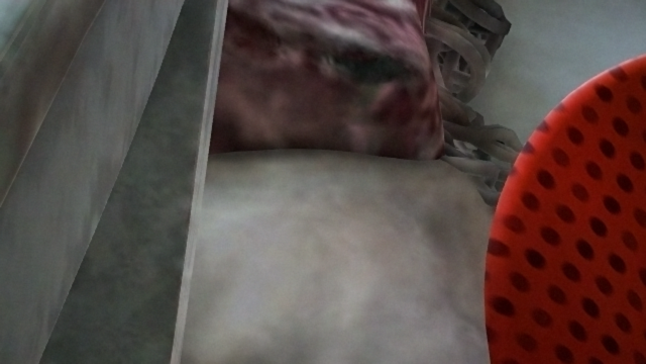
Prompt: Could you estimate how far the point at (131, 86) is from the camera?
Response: 21.1 cm

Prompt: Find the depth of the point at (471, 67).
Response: 53.4 cm

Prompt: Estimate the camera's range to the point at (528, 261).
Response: 31.7 cm

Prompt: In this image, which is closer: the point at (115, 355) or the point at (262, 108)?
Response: the point at (115, 355)

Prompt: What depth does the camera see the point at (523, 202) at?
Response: 32.6 cm

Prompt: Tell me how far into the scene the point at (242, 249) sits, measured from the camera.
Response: 43.1 cm

